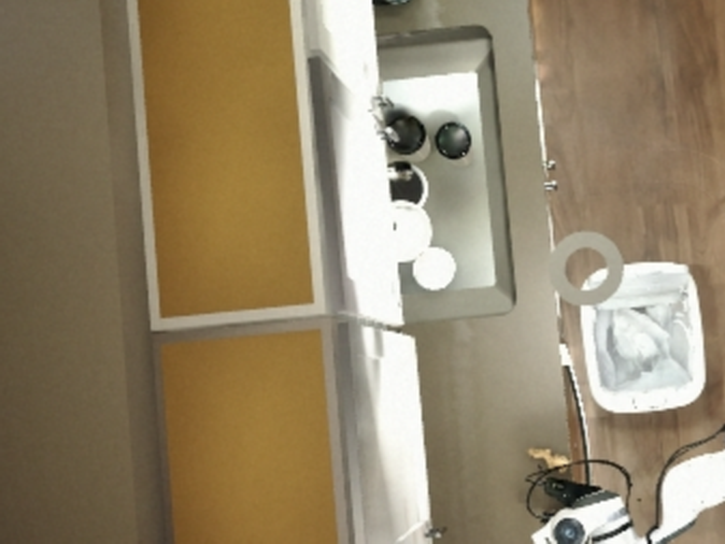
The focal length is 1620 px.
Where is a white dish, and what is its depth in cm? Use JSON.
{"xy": [429, 272], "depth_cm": 422.6}
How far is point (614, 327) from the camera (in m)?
4.496
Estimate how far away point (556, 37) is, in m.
4.998
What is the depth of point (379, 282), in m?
3.197
